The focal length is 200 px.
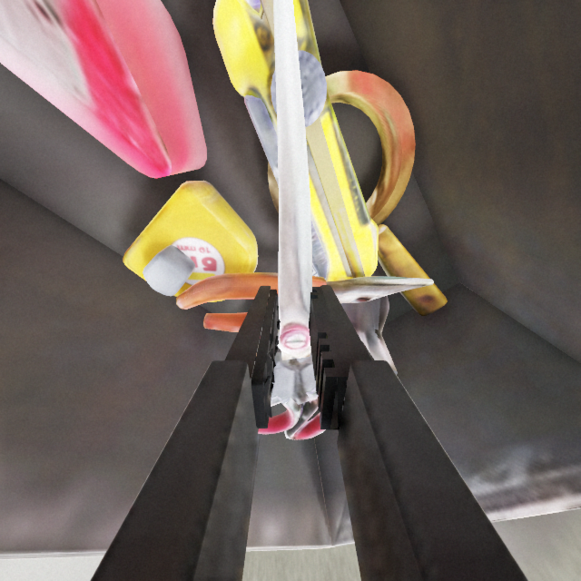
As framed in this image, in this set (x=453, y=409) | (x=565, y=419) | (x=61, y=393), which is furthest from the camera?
(x=453, y=409)

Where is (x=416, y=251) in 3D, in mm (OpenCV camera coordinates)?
(108, -34, 171)

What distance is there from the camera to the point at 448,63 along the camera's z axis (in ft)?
0.234

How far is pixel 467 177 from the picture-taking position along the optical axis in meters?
0.099

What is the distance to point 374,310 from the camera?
0.572ft

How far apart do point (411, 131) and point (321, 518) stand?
0.875 ft

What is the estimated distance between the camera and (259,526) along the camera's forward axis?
0.387 feet

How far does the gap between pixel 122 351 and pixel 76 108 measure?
0.383ft

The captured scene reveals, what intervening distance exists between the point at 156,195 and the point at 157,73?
0.075 metres

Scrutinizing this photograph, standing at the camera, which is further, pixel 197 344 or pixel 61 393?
pixel 197 344

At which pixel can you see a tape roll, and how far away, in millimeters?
(396, 126), 103 millimeters

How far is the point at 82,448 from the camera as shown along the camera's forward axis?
8.5 cm

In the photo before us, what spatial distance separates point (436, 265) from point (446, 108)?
0.130 m

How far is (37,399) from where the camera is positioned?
84 mm

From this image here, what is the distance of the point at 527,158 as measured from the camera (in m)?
0.070

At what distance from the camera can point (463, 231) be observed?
0.133m

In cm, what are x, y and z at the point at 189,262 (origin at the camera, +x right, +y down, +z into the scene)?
(-6.0, -1.7, 11.9)

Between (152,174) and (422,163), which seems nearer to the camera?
(152,174)
